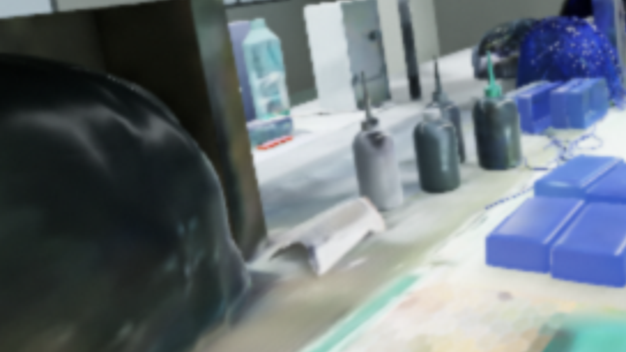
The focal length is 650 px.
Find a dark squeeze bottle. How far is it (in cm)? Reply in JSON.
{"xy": [443, 162], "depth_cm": 96.6}
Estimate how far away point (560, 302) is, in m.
0.62
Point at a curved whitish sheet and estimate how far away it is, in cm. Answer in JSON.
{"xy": [364, 217], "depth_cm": 85.8}
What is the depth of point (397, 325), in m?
0.62
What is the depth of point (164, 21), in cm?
77.1
